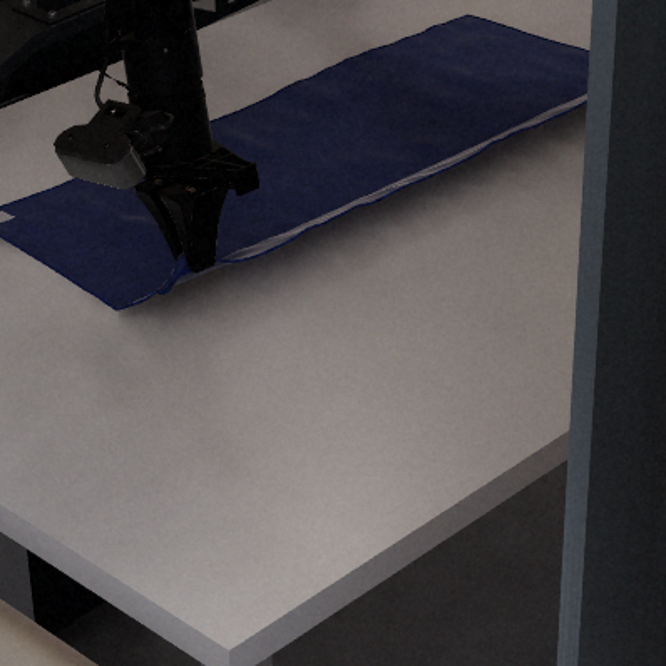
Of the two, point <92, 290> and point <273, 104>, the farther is point <273, 104>.
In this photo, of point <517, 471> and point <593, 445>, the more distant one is point <517, 471>.
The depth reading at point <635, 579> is 85 centimeters.
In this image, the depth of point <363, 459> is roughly 145 centimeters.
